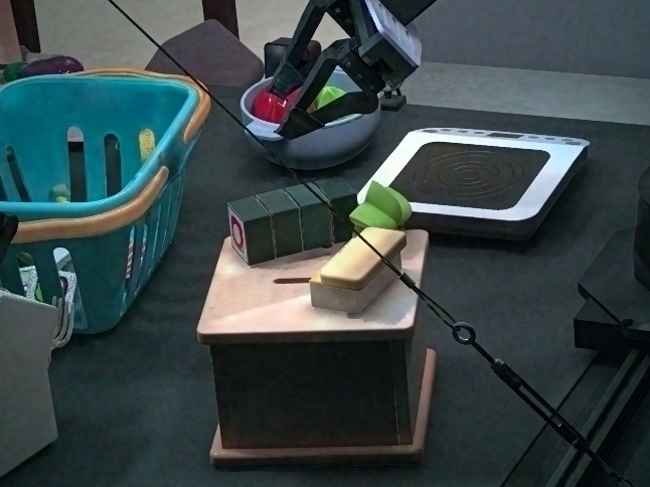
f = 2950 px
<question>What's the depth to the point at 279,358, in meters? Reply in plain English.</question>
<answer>Depth: 2.04m.</answer>
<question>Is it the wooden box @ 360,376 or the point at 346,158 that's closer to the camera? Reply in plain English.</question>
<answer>The wooden box @ 360,376 is in front.</answer>
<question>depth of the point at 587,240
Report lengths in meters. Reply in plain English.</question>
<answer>2.34m, roughly.</answer>
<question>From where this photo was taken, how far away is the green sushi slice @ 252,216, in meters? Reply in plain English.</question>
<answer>Depth: 2.10m.</answer>
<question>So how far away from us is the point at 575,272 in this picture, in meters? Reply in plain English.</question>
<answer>Its depth is about 2.30m.</answer>
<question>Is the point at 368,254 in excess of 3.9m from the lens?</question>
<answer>No.</answer>
